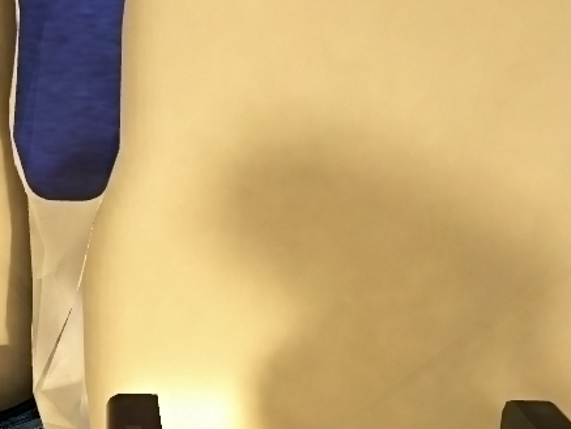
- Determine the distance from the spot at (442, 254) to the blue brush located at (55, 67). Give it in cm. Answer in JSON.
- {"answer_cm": 11.3}
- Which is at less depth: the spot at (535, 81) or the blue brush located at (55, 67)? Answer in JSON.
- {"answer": "blue brush located at (55, 67)"}
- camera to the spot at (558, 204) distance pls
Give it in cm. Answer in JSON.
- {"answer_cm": 32.9}
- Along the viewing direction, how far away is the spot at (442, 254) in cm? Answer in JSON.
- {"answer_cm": 32.4}
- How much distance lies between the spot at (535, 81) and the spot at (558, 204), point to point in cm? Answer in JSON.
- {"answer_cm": 3.3}
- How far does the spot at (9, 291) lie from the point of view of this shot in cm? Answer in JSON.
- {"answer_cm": 29.7}
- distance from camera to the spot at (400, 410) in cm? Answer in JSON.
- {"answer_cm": 33.1}
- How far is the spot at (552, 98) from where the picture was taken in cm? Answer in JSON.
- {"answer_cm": 32.1}
